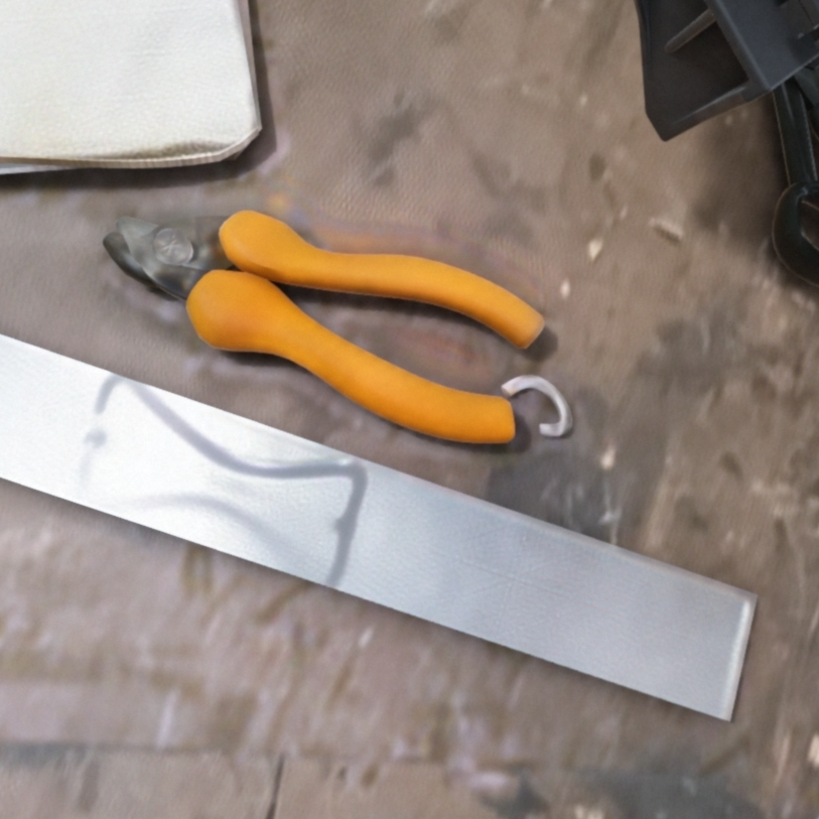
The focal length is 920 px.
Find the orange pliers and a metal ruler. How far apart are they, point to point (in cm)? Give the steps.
Orange pliers: at (259, 314), depth ≈ 30.7 cm
Metal ruler: at (432, 576), depth ≈ 30.8 cm
Difference in the image plane ≈ 10.5 cm
Depth difference = 30.8 - 30.7 = 0.1 cm
Straight-line distance = √(difference in the image plane² + depth difference²) = √(10.5² + 0.1²) = 10.5 cm
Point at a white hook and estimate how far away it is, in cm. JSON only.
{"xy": [509, 387], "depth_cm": 33.2}
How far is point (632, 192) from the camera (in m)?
0.37
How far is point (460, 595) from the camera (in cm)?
30.8
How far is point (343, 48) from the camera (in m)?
0.37
